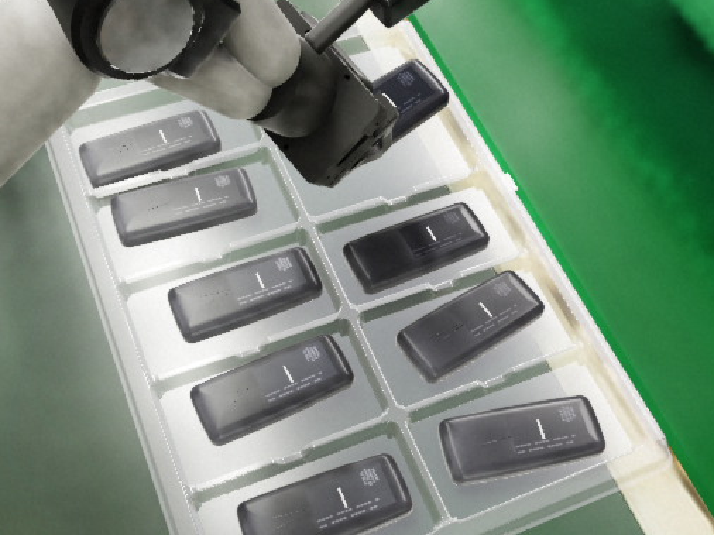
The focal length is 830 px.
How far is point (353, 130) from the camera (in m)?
0.500
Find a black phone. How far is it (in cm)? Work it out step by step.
Position in the image: (271, 297)
Endpoints: (173, 318), (316, 270)
Span in the image = √((316 − 173)² + (318 − 270)²) = 151 px
Real span ≈ 10.9 cm
Distance = focal length × real span / span in the image = 830 × 10.9 / 151 = 59.9 cm
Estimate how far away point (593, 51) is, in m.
0.758
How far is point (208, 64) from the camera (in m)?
0.444
